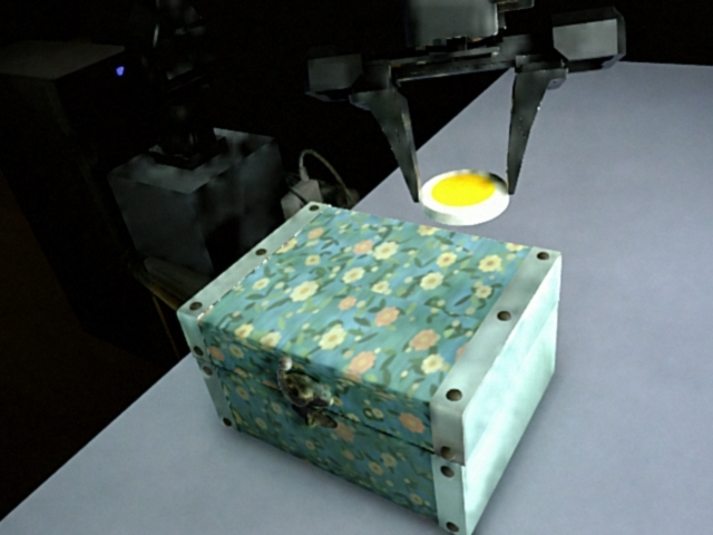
Is the distance from the camera to the teal patterned box seen at (401, 331) smaller than the distance from the camera to pixel (133, 40)?
a: Yes b: No
Answer: a
I'd like the distance from the camera to pixel (341, 487).
a: 636 mm b: 329 mm
Answer: b
Tell me how far into the scene pixel (374, 409) sits, measured from the camera.
a: 57 mm b: 276 mm c: 126 mm d: 26 mm
Answer: b
